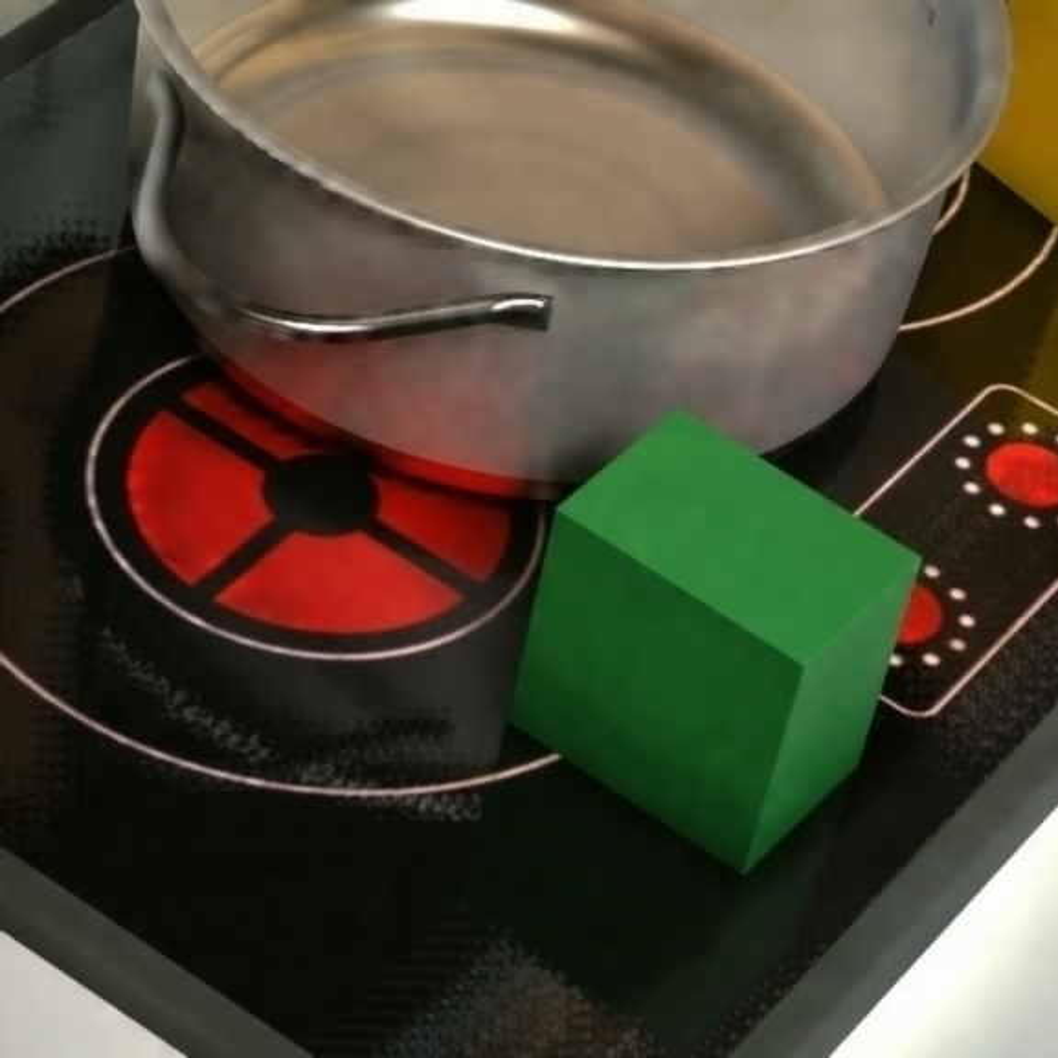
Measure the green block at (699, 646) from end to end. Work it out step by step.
Real size ~ 4.6 cm
Opposite edges: (612, 789), (801, 483)
Size in pixels = sqrt((801 - 612)**2 + (789 - 483)**2) = 360 px
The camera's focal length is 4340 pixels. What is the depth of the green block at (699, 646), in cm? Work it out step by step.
Depth = focal length * real size / size in pixels = 4340 * 4.6 / 360 = 55.5 cm
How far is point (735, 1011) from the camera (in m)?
0.53
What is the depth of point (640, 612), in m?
0.53
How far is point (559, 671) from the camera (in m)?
0.54
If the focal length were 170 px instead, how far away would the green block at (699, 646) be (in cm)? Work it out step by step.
Depth = focal length * real size / size in pixels = 170 * 4.6 / 360 = 2.2 cm
